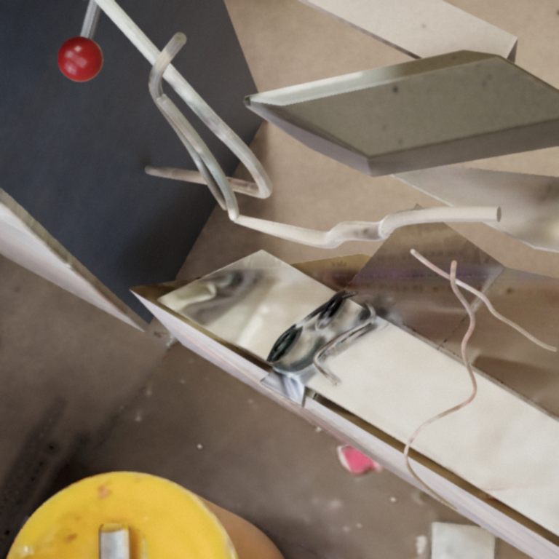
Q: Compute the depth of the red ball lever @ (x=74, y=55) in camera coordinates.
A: 1.21 m
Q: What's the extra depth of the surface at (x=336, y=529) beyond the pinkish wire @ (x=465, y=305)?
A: 0.92 m
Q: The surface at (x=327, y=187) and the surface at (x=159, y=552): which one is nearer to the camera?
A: the surface at (x=159, y=552)
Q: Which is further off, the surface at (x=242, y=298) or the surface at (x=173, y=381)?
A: the surface at (x=173, y=381)
